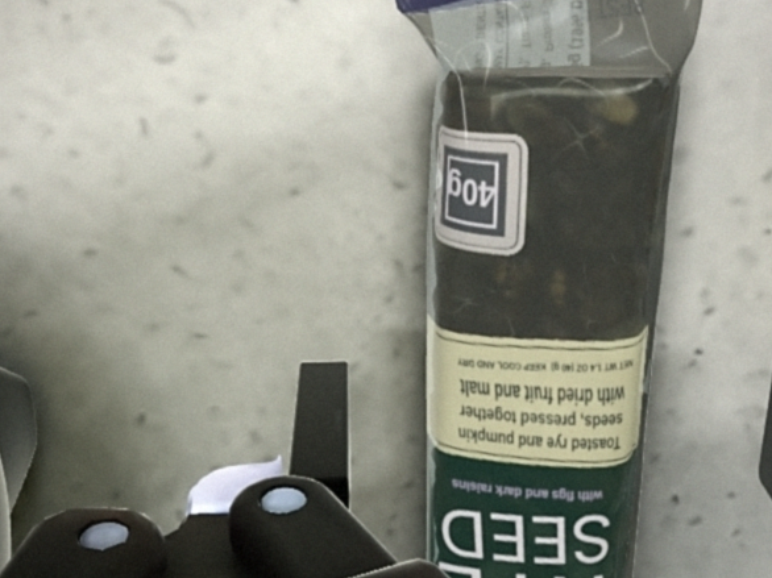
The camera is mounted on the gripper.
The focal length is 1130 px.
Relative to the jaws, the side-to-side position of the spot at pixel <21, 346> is four inches left.
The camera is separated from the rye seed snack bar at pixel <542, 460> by seven inches.
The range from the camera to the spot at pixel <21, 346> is eight inches.
